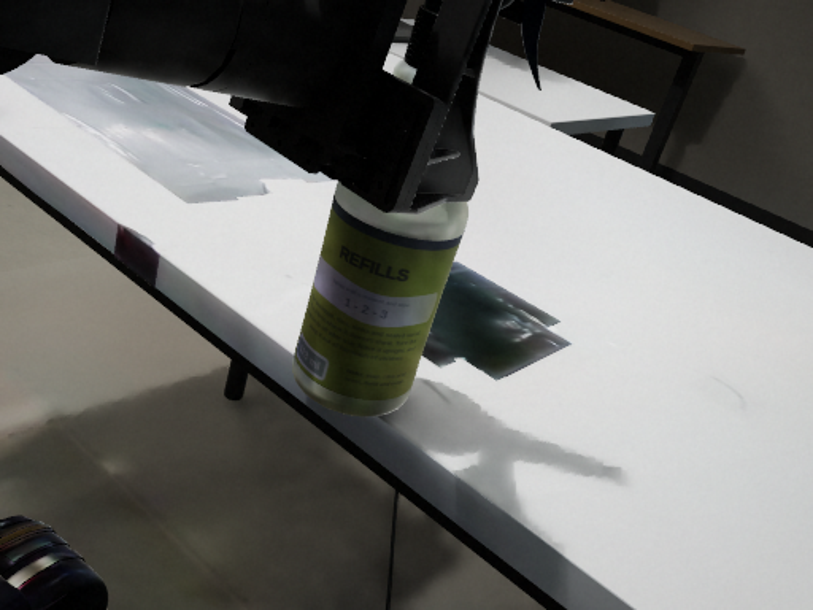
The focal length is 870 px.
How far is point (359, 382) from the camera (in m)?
0.458
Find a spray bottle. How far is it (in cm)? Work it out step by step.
Location: (397, 289)
Edge pixels: (312, 285), (434, 315)
Apparent span = sqrt((434 - 312)**2 + (315 - 285)**2) = 126 px
Actual span ~ 6.7 cm
Depth = focal length * actual span / apparent span = 870 * 6.7 / 126 = 46.3 cm
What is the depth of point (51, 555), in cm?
58.1
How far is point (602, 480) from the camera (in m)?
0.486
